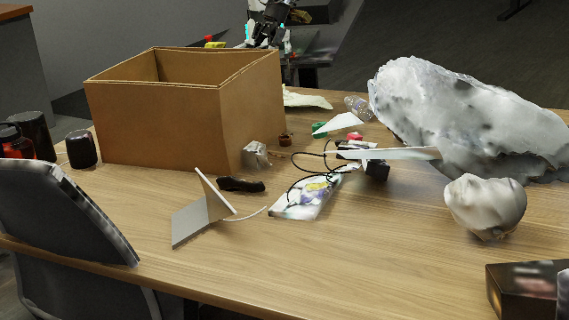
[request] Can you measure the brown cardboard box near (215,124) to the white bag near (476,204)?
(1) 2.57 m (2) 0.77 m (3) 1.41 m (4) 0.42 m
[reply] (2) 0.77 m
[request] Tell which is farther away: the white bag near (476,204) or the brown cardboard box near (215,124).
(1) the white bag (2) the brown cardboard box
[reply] (2) the brown cardboard box
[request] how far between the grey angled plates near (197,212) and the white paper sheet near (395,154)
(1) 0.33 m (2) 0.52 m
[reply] (2) 0.52 m
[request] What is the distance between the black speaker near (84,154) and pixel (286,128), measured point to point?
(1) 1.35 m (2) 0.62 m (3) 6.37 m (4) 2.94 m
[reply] (2) 0.62 m
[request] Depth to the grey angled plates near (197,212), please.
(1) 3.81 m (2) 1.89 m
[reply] (2) 1.89 m
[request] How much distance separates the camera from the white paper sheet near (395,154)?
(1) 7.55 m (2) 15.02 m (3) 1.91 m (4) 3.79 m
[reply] (3) 1.91 m
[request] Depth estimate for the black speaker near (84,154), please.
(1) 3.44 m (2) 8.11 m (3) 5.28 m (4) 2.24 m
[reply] (4) 2.24 m
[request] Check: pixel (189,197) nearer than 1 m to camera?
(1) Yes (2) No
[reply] (2) No
